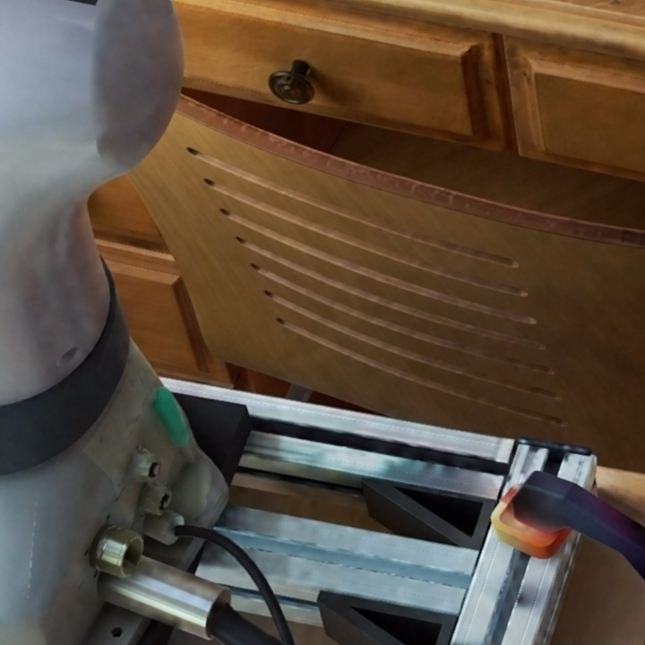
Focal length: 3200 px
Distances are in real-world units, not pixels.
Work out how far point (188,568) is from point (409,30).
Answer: 1.5 feet
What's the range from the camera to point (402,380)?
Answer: 6.6 feet
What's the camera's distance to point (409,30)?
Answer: 6.3 feet
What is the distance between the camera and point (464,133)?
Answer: 6.5 feet
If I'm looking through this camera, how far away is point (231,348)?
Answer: 7.0 feet
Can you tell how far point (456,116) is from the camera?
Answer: 6.5 feet
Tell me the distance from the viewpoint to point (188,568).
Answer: 5.2 feet
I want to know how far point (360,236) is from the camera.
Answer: 5.9 feet
